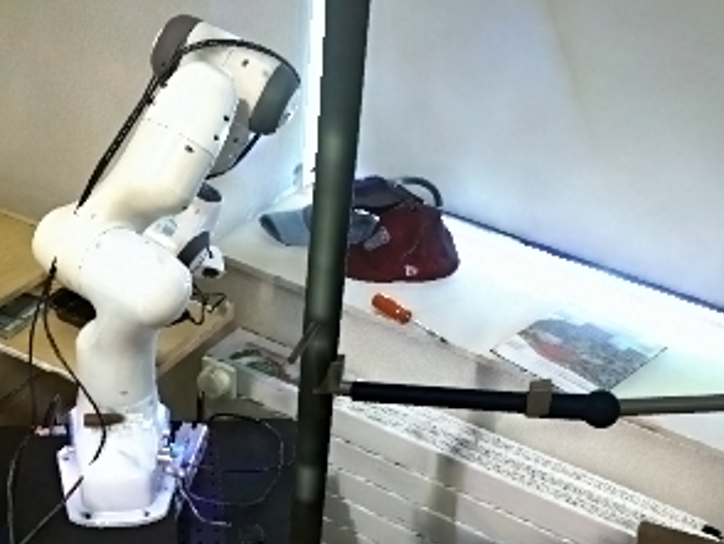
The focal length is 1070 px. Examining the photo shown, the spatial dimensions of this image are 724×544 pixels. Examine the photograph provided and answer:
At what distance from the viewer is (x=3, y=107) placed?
8.002 ft

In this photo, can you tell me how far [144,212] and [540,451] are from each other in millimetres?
965

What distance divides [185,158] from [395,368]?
0.862m

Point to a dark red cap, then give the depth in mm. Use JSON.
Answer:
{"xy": [395, 232], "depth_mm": 2246}

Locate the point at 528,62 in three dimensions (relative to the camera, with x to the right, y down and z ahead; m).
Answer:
(0.327, -0.411, 2.160)

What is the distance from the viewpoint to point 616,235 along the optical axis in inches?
86.73

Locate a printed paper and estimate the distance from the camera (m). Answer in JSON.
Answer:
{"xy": [607, 350], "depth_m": 2.038}

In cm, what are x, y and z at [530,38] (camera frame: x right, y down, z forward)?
(32.8, -45.4, 213.7)

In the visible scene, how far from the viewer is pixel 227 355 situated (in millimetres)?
2220

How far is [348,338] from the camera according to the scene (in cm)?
217.3

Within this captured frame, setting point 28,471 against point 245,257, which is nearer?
point 28,471

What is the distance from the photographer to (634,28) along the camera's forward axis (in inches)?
79.60

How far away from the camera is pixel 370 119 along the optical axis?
95.19 inches

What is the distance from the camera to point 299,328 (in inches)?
87.95

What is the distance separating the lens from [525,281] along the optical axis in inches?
88.44

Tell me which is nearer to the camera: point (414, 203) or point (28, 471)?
point (28, 471)

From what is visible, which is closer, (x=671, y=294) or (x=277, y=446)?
(x=277, y=446)

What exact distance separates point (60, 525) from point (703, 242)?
1329 mm

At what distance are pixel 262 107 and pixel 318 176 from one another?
1.168 feet
